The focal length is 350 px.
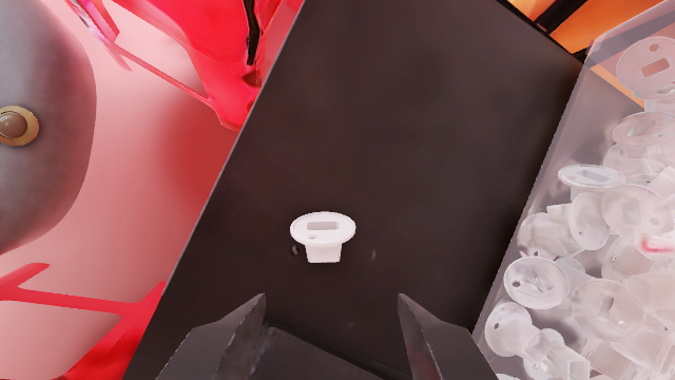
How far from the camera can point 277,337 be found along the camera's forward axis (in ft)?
0.598

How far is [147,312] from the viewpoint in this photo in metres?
0.686

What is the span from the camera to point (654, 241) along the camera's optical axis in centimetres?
13.9

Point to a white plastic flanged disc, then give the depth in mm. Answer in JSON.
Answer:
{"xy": [316, 226], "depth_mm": 187}

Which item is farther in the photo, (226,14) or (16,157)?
(16,157)

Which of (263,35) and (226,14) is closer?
(226,14)

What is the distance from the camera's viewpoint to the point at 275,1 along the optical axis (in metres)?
0.454

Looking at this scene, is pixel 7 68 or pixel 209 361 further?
pixel 7 68

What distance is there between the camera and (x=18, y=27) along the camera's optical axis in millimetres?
563

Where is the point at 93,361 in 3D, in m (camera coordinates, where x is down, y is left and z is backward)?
(0.249, 0.355, -0.506)

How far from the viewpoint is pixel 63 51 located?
24.58 inches

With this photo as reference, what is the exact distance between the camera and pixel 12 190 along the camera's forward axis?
0.570m

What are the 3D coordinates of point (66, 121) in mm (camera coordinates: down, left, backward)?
(-124, 494, -635)

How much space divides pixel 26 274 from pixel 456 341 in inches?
36.57

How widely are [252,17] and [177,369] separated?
0.440 m

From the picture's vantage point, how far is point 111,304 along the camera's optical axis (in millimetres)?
682

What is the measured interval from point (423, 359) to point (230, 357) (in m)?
0.049

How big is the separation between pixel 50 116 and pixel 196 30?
1.206 feet
